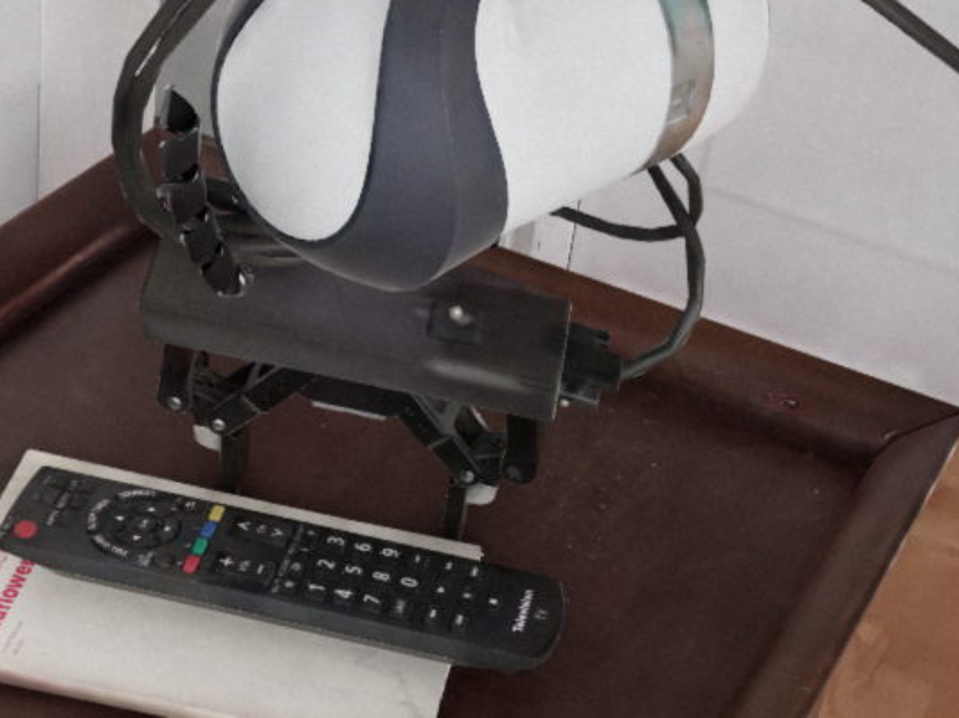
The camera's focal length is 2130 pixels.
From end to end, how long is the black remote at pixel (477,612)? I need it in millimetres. around 210 mm
